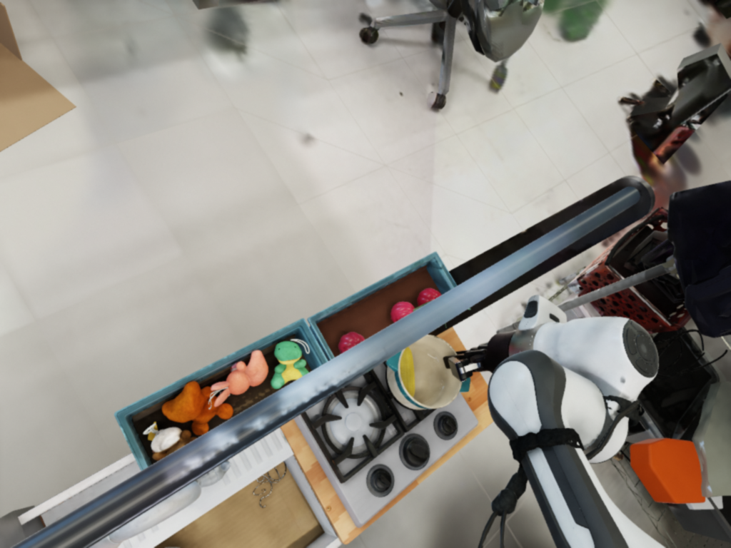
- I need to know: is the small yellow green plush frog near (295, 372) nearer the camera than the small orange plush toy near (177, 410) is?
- no
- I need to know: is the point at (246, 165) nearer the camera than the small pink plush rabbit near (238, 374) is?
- no
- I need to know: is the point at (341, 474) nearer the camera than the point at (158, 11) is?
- yes
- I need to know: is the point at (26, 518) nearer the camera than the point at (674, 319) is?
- yes
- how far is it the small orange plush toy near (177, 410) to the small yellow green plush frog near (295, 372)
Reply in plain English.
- Straight line: 16 cm.
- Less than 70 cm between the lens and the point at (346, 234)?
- no
